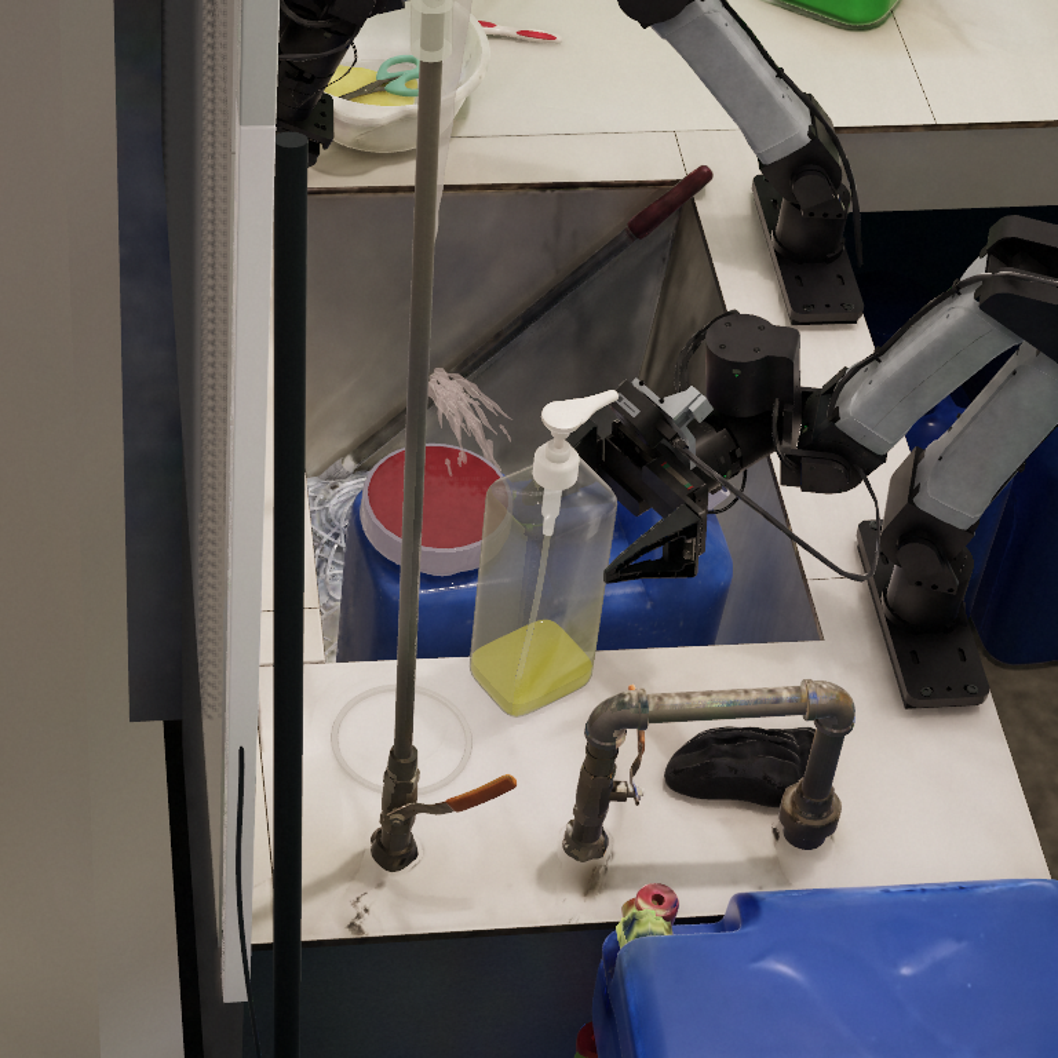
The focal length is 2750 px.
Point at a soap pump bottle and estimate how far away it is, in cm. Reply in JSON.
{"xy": [543, 620], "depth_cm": 212.7}
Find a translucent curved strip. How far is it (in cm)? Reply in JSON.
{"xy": [386, 688], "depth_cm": 220.9}
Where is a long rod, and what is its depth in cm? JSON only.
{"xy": [645, 216], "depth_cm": 267.6}
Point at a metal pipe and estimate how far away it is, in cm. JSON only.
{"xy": [387, 850], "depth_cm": 208.7}
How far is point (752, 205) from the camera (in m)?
2.670
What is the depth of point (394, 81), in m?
2.704
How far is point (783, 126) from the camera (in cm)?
246.6
